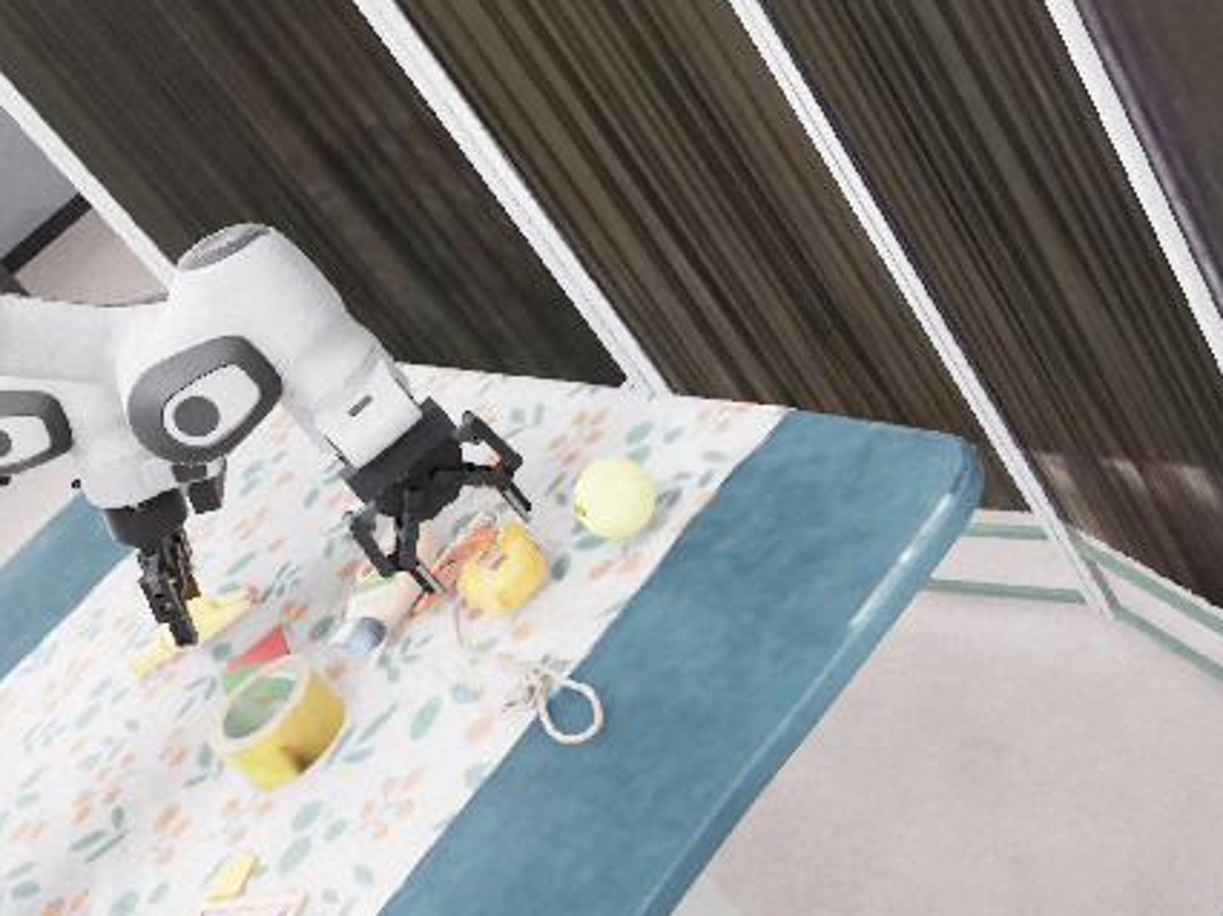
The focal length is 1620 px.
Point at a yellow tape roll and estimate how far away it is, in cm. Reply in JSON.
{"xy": [282, 736], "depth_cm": 131.8}
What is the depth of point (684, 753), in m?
1.10
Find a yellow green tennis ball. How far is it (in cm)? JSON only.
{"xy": [618, 486], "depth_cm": 130.1}
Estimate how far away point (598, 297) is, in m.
2.12
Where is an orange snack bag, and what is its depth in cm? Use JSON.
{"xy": [492, 526], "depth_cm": 138.5}
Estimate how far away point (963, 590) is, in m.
2.19
